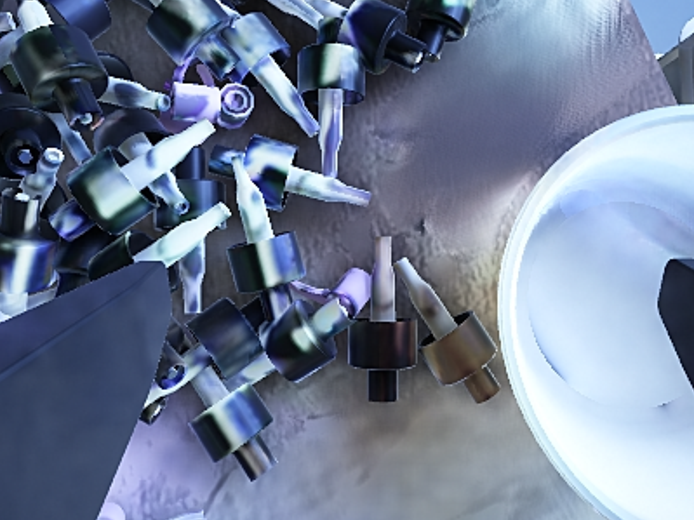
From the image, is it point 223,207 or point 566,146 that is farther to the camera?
point 566,146

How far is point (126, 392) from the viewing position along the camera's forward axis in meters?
0.094

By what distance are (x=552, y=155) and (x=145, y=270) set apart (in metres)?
0.250

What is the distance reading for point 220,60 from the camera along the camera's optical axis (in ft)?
0.879

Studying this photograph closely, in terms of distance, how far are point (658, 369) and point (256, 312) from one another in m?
0.194

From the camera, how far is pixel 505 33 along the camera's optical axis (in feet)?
1.010

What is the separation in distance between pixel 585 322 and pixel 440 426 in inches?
3.37

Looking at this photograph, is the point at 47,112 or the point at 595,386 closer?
the point at 47,112

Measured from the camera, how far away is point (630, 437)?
295mm

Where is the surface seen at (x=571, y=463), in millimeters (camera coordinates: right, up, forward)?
(81, -73, 229)

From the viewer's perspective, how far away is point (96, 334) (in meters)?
0.085

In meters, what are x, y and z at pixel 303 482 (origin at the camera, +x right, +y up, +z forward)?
(-0.019, -0.102, 0.299)

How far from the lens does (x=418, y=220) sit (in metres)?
0.304

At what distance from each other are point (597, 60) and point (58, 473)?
307 mm

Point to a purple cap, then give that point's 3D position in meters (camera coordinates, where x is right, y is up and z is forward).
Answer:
[359,293], at (0.006, -0.014, 0.282)

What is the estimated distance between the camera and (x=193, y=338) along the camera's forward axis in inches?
11.45

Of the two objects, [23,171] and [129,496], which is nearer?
[23,171]

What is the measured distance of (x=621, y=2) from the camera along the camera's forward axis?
310 millimetres
